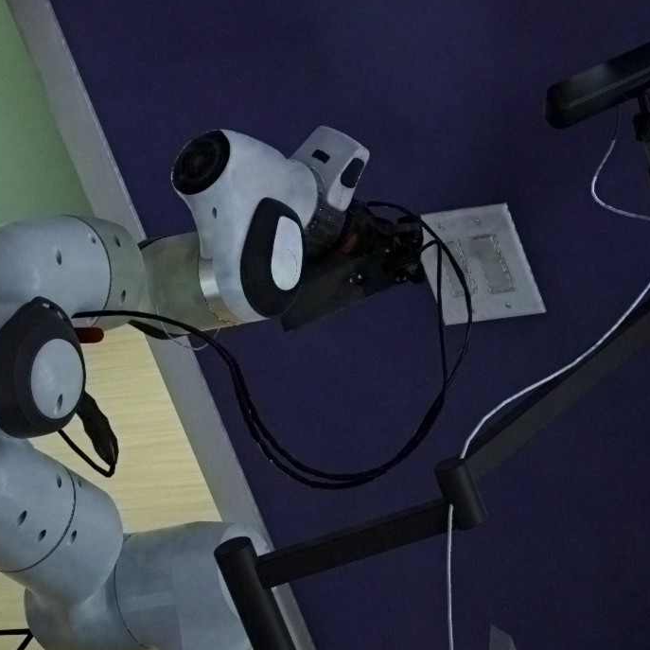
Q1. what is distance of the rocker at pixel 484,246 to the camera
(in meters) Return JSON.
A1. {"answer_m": 3.77}

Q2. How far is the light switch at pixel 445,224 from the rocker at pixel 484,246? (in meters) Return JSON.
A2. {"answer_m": 0.05}

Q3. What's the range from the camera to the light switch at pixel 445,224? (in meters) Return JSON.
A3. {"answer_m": 3.79}

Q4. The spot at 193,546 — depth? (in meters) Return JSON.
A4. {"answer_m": 3.29}

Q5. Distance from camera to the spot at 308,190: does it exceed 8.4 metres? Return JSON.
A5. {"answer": false}

